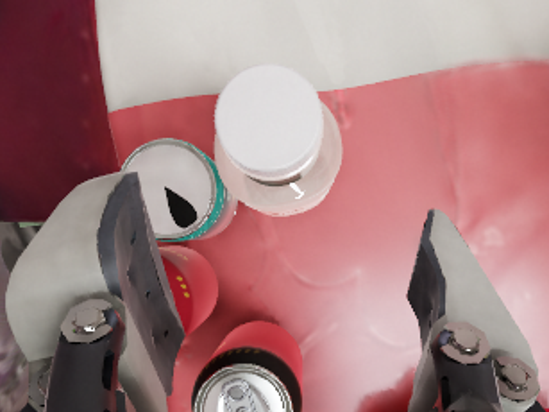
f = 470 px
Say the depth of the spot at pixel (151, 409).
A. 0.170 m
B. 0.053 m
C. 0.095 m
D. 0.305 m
C. 0.095 m
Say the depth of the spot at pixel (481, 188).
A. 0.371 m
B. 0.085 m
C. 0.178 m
A. 0.371 m
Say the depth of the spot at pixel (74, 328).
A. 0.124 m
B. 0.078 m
B. 0.078 m
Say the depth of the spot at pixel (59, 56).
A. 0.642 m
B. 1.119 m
A. 0.642 m
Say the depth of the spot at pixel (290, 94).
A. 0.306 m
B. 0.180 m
B. 0.180 m
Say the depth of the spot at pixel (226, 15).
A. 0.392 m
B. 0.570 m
A. 0.392 m
